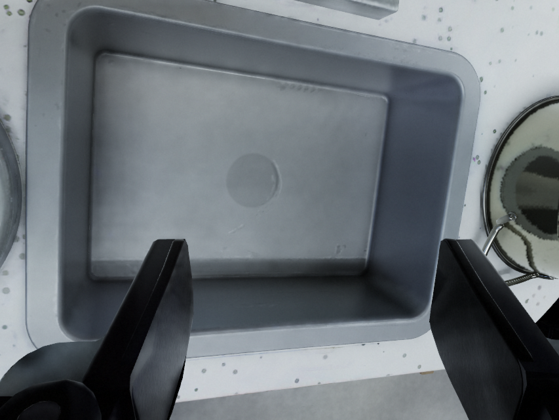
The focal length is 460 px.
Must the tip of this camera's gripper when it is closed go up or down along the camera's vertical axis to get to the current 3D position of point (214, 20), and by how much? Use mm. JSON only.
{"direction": "up", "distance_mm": 106}

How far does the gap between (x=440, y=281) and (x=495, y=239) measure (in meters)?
0.250

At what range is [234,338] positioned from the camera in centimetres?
25.9

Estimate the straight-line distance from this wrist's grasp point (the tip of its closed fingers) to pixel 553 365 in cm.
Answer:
5.0

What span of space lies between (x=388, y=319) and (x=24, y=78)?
0.244 m

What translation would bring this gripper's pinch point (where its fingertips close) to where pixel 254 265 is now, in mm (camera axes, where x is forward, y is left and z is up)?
(231, 25, -26)

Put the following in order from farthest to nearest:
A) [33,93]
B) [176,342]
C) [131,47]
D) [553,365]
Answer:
1. [131,47]
2. [33,93]
3. [176,342]
4. [553,365]

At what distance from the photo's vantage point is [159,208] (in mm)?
299

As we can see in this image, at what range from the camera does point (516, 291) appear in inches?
13.23

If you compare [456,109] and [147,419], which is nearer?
[147,419]

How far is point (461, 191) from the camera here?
0.975 feet

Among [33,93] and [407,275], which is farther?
[407,275]

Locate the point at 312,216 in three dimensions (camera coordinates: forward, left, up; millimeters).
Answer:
(339, -25, -5)

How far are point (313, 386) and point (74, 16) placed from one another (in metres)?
0.920

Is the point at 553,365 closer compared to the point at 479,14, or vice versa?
the point at 553,365

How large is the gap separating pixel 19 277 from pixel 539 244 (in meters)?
0.291

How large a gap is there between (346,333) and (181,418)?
0.719 m

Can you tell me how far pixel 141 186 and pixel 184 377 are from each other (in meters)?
0.119

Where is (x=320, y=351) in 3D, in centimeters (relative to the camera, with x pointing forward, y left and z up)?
(28.4, -2.5, -8.8)

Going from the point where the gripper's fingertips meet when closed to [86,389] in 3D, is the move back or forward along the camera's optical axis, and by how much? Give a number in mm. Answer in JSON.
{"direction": "back", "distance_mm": 45}

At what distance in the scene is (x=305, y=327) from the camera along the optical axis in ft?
0.902

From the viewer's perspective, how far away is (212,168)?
0.306m

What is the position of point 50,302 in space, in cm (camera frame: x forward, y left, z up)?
(22.1, 11.0, -4.5)

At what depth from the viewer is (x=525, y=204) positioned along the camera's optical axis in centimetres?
27.9

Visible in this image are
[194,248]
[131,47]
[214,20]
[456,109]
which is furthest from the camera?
[194,248]

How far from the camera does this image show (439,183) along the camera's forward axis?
0.300m

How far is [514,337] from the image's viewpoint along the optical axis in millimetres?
64
